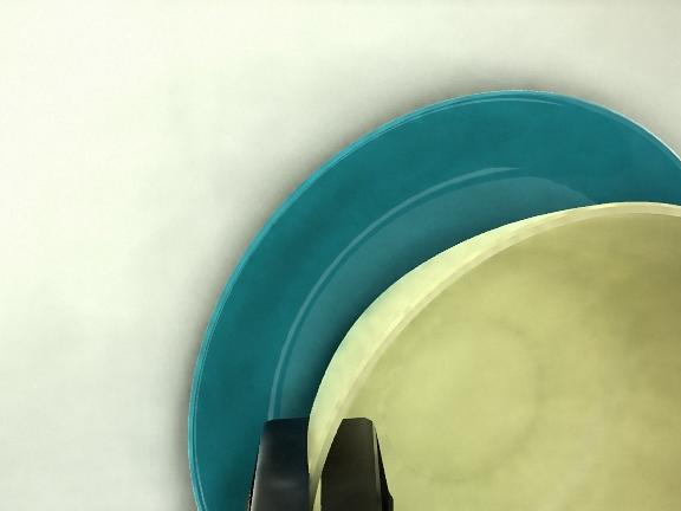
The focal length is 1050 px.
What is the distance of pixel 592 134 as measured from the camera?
16.5 centimetres

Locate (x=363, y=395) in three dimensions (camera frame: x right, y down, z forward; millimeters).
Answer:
(4, 22, 163)

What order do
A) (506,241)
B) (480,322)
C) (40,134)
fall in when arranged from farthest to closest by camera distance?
1. (480,322)
2. (40,134)
3. (506,241)

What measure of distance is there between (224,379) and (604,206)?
0.196ft

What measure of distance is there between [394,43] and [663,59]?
50mm

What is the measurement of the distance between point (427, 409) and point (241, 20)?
0.223 feet

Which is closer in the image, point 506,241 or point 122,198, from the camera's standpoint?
point 506,241

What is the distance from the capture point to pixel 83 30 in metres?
0.144

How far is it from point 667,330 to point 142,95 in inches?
3.48

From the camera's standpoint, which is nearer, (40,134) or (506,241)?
(506,241)

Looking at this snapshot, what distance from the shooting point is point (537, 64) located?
171 millimetres

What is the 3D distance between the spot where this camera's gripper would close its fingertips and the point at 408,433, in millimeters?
29

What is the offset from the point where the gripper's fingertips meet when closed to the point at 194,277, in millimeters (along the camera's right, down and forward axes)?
(-19, -28, 15)

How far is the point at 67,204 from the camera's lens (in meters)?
0.149

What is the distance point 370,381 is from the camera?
0.534 ft

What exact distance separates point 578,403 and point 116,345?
7.7 centimetres

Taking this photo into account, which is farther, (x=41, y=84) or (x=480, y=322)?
(x=480, y=322)

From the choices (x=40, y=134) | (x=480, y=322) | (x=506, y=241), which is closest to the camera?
(x=506, y=241)

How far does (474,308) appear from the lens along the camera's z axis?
167mm

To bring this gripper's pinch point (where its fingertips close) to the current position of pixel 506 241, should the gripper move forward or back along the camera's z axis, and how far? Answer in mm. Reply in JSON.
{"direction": "back", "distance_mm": 19}

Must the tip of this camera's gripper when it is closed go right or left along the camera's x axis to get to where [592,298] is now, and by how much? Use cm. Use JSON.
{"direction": "right", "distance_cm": 4.3}

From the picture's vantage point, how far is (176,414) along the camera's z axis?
0.164m

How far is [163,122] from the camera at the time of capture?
0.151 metres

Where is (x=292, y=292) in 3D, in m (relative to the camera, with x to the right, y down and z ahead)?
(-0.007, 0.006, 0.157)

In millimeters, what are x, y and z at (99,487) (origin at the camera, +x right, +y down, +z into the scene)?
(-37, 36, 162)

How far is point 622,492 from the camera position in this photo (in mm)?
175
